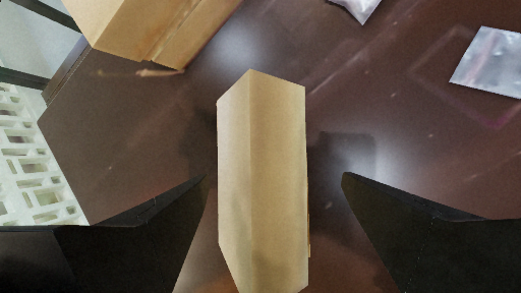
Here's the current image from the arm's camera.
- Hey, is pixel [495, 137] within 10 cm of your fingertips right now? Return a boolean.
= False
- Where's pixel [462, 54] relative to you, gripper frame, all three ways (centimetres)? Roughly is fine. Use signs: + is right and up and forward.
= [+17, +8, +7]
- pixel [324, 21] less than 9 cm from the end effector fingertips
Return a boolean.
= False
